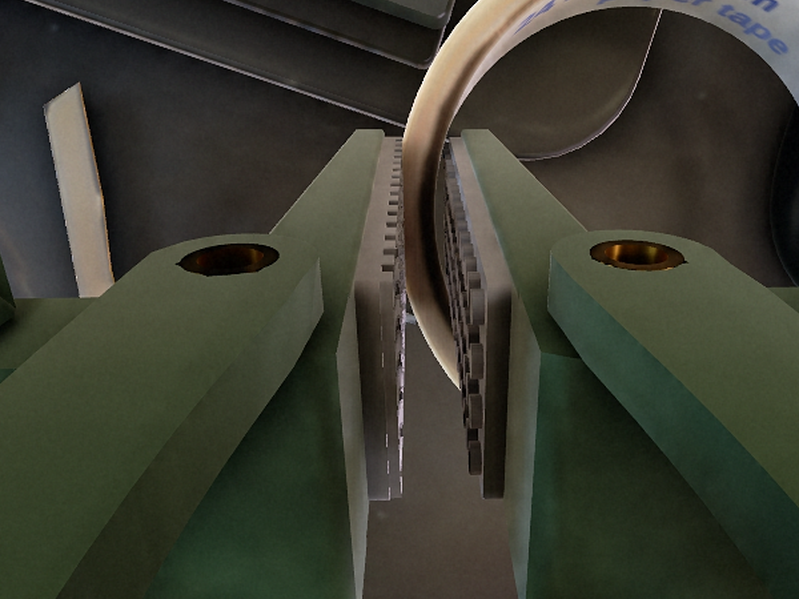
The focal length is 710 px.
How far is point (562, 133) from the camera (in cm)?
17.3
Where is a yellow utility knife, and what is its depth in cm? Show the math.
Pixel: (73, 156)
Edges: (60, 195), (100, 187)
Span in the image = √((100 - 60)² + (195 - 187)²) = 41 px
Physical span ≈ 1.1 cm
Depth = focal length × physical span / span in the image = 710 × 1.1 / 41 = 19.0 cm
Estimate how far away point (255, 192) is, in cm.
19.1
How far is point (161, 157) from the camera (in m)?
0.19
